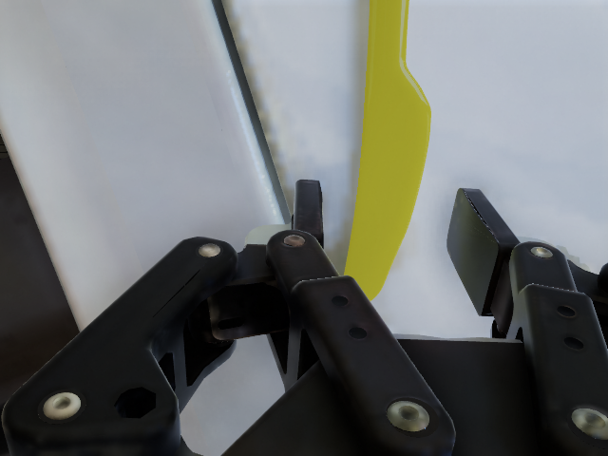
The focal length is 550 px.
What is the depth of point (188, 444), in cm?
20.1
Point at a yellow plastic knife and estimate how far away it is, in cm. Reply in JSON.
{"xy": [374, 215], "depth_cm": 18.5}
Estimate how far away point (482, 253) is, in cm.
14.3
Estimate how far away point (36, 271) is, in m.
1.120
